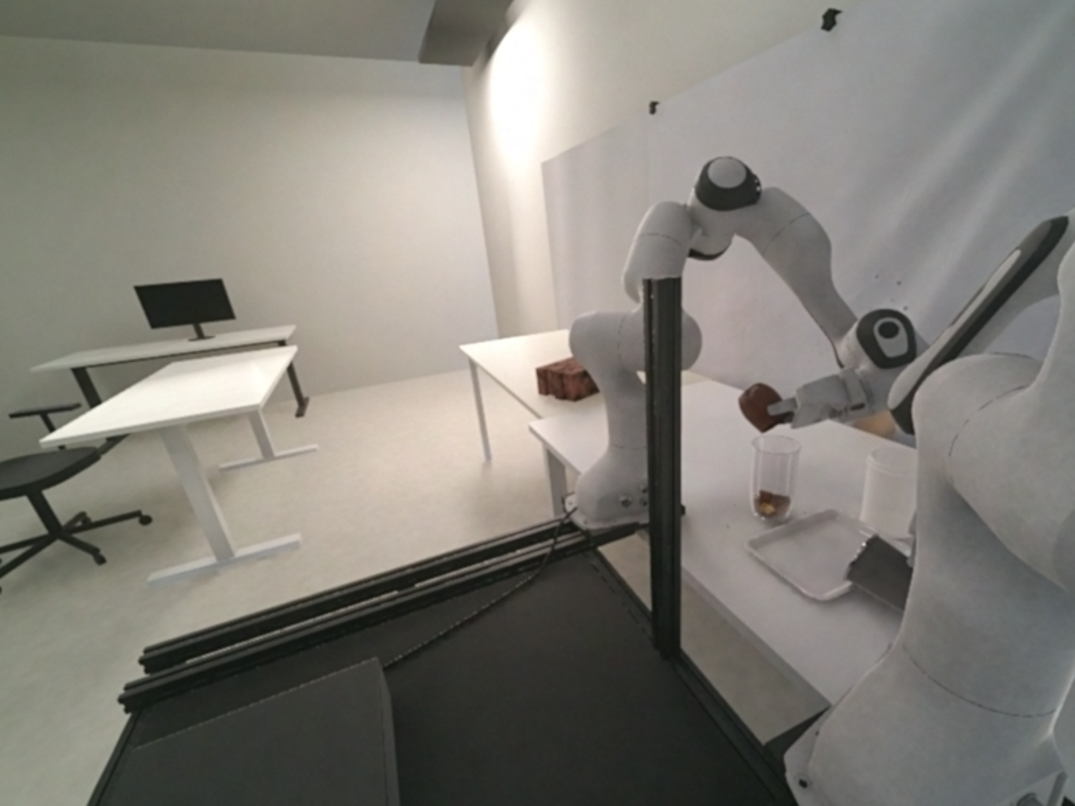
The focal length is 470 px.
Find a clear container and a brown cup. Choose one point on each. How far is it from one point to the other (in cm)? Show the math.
Clear container: at (783, 467), depth ≈ 85.4 cm
Brown cup: at (760, 394), depth ≈ 85.8 cm
Difference in the image plane ≈ 14.1 cm
Depth difference = 85.8 − 85.4 = 0.4 cm
Straight-line distance = √(difference in the image plane² + depth difference²) = √(14.1² + 0.4²) = 14.1 cm
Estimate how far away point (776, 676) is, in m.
1.44
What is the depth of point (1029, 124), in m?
0.87
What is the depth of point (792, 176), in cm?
134.9
